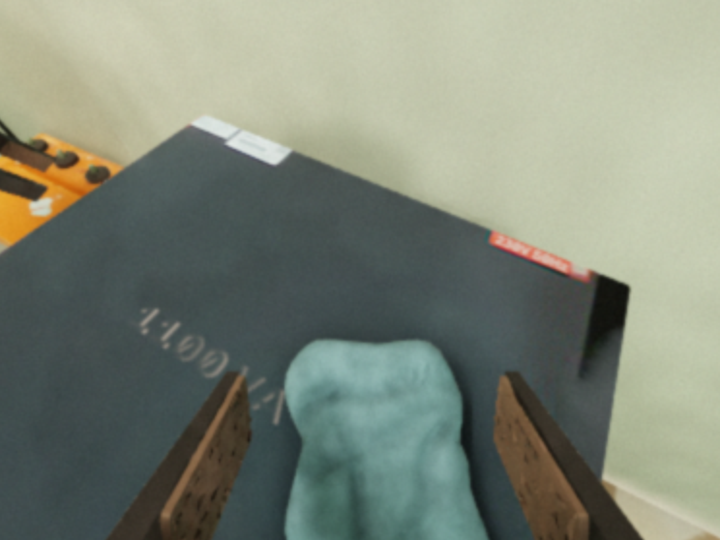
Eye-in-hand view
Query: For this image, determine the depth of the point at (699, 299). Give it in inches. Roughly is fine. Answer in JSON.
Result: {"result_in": 11}
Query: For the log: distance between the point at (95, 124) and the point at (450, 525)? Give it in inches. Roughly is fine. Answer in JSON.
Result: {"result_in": 26}
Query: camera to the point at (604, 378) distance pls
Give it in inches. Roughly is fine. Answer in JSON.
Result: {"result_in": 7}
